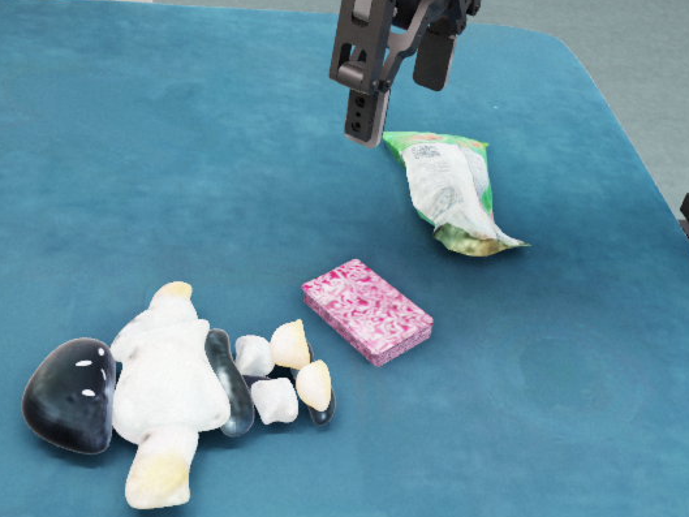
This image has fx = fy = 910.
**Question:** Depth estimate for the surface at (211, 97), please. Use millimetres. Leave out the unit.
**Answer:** 913

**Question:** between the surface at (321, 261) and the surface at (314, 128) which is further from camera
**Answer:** surface at (314, 128)

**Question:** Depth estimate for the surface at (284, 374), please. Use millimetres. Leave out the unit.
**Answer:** 640

